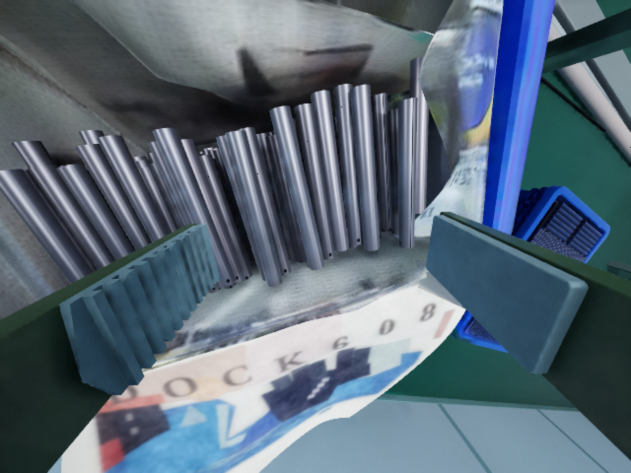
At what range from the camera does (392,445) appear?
1.01 m

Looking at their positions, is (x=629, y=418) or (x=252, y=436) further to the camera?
(x=252, y=436)

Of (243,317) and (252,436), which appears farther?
(252,436)

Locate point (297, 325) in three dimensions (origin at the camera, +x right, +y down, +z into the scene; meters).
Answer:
(-0.015, 0.076, 0.180)

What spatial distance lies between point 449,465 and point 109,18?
68.65 inches

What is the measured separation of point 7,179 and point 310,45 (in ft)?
0.77

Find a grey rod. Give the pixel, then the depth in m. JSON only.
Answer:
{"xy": [358, 101], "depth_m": 0.164}

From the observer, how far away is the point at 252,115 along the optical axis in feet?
0.93

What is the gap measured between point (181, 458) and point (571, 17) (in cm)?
149.1

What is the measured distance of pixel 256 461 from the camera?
0.807 feet

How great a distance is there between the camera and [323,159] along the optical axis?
18.4cm

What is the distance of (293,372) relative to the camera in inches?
8.60

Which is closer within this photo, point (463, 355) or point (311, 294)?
point (311, 294)

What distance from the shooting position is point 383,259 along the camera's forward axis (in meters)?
0.23

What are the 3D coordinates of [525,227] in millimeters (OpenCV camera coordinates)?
(705, -32, 712)

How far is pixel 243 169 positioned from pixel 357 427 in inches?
52.15

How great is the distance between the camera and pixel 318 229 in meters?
0.21

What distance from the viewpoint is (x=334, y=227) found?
20.6 cm
